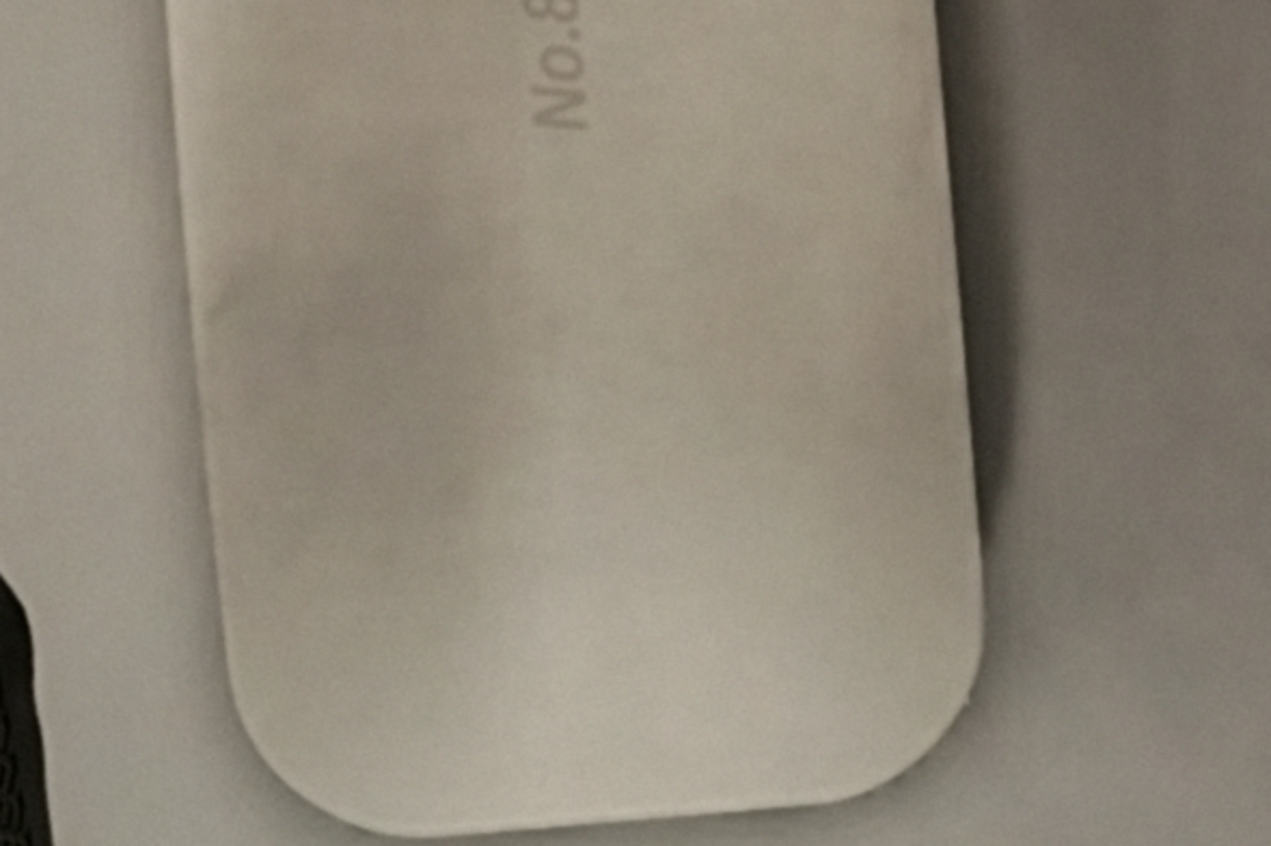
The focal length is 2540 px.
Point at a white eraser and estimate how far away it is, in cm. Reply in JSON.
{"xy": [460, 419], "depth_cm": 19.6}
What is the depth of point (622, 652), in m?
0.199
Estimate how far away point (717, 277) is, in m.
0.196
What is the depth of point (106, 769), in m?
0.224
